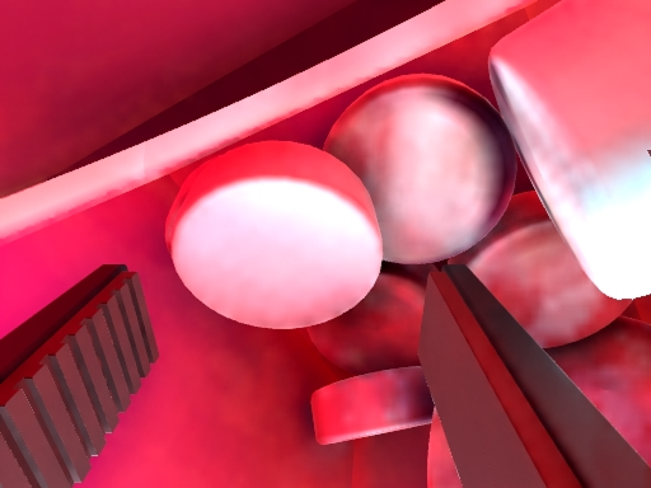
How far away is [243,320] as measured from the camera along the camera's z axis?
0.305ft

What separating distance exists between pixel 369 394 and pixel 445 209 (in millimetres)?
61

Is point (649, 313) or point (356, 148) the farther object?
point (649, 313)

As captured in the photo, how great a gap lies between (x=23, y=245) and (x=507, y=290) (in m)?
0.12

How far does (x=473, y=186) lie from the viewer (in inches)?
3.35

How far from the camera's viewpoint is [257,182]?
67 millimetres

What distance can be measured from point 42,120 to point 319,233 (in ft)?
0.22

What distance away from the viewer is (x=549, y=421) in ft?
0.12

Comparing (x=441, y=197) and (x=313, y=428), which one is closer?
(x=441, y=197)

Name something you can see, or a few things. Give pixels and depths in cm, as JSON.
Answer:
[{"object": "disc", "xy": [365, 407], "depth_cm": 10.7}]

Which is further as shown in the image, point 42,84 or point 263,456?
point 263,456

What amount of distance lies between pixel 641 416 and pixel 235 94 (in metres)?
0.15

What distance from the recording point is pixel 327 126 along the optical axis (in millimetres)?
104

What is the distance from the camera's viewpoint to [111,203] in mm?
99

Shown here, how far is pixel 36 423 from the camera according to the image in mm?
44

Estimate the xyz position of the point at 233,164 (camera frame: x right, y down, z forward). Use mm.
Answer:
(-19, -16, 71)

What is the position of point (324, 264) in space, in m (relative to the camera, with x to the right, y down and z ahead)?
(0.000, 0.005, 0.081)

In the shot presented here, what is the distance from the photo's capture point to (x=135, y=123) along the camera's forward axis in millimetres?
123
